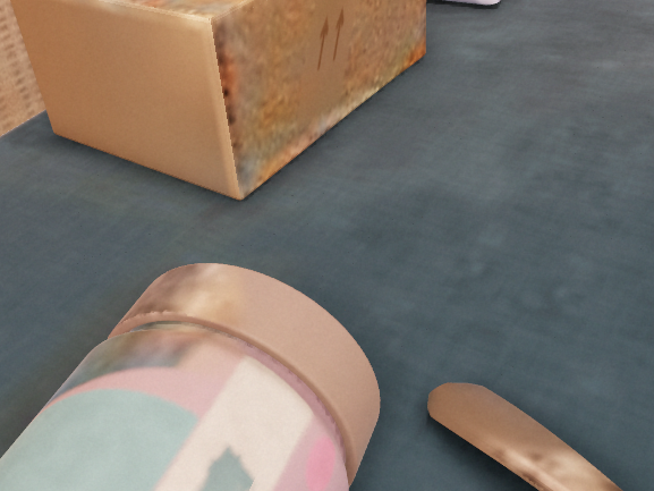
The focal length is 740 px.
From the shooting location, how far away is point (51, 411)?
104 millimetres

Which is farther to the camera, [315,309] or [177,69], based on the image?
[177,69]

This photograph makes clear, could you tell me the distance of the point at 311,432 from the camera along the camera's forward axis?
107mm

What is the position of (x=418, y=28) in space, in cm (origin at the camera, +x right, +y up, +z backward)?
(3.5, 8.2, -28.3)

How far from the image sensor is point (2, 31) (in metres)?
0.936

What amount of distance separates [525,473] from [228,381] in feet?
0.195

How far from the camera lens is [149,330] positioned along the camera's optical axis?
0.370 ft

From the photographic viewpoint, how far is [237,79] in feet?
0.667

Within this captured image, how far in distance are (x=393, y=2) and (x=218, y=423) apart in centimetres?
20.0

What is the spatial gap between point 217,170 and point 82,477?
14.0cm

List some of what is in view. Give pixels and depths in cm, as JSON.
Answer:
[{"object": "brown cardboard box", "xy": [189, 50], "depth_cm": 19.8}, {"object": "metal spoon", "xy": [523, 451], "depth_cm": 13.6}]

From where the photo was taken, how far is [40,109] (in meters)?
1.023

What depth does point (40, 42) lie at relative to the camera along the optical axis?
0.237m

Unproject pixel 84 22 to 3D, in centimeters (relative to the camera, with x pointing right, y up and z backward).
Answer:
(-7.2, 6.6, -21.7)

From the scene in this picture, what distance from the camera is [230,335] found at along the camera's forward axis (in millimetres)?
113
